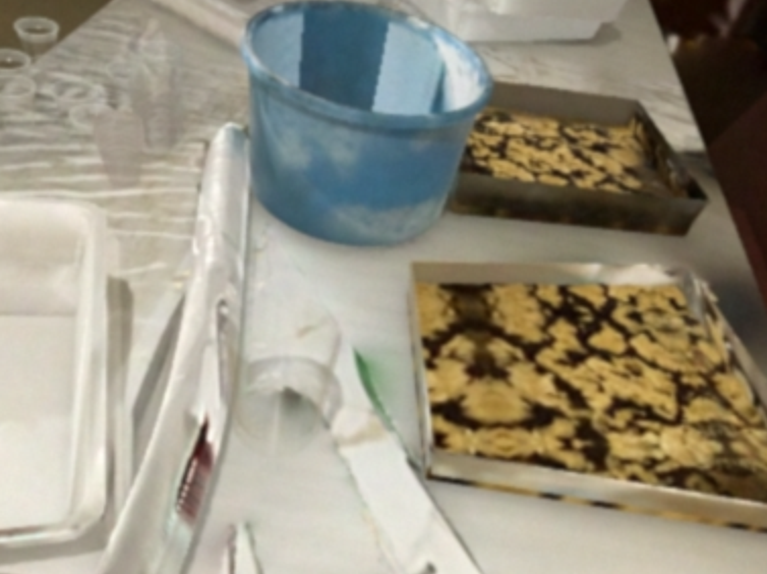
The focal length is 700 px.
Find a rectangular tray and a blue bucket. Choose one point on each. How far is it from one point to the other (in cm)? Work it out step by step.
Rectangular tray: at (706, 450), depth ≈ 61.8 cm
Blue bucket: at (346, 139), depth ≈ 63.8 cm
Gap in the image plane ≈ 42.8 cm
Depth gap = 63.8 − 61.8 = 2.0 cm
Distance = √(gap in the image plane² + depth gap²) = √(42.8² + 2.0²) = 42.8 cm
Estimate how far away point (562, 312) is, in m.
0.708
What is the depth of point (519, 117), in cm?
98.5
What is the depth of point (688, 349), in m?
0.710
